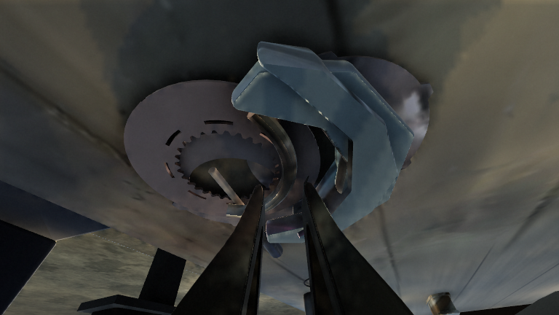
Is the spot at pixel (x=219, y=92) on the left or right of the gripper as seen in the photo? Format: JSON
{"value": "left"}

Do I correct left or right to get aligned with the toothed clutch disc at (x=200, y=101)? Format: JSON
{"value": "left"}

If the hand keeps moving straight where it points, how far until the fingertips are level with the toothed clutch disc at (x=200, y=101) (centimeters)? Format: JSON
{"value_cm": 1.5}

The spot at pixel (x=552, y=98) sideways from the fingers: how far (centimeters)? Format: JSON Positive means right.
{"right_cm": 14.1}

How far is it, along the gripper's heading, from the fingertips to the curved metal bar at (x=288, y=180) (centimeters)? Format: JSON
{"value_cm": 0.6}

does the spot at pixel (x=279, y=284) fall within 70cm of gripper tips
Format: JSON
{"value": true}

